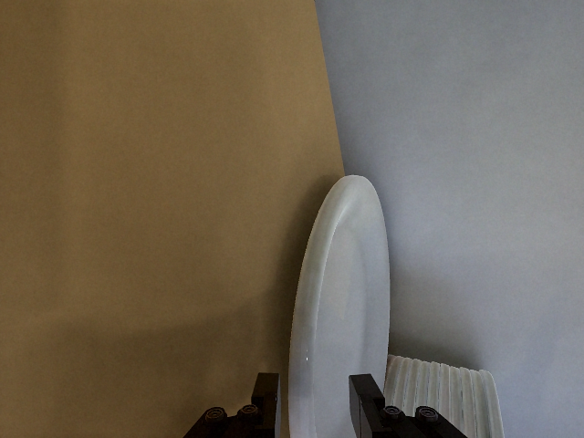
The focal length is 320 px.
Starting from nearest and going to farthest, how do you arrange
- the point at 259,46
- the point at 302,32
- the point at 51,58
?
1. the point at 51,58
2. the point at 259,46
3. the point at 302,32

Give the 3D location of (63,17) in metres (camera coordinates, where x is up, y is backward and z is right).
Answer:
(0.043, -0.068, -0.049)

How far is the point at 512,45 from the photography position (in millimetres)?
188

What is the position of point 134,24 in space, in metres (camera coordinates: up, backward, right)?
(0.052, -0.084, -0.042)

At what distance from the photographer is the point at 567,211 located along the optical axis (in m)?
0.23

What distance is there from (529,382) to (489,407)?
122 mm

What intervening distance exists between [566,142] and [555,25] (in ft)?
0.23

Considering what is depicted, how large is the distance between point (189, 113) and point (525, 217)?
251 millimetres

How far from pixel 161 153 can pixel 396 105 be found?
0.19m

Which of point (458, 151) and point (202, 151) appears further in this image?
point (458, 151)

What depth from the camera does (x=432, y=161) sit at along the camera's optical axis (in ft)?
0.79

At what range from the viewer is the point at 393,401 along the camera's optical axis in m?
0.26

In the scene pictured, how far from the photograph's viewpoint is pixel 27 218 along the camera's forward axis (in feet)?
0.20

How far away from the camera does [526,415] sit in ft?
1.14

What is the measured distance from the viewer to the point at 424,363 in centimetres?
31.0

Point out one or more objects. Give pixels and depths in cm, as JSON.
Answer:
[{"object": "white plate", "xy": [484, 430], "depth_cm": 23.0}]

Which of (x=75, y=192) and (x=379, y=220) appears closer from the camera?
(x=75, y=192)

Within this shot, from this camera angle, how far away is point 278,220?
0.15 metres
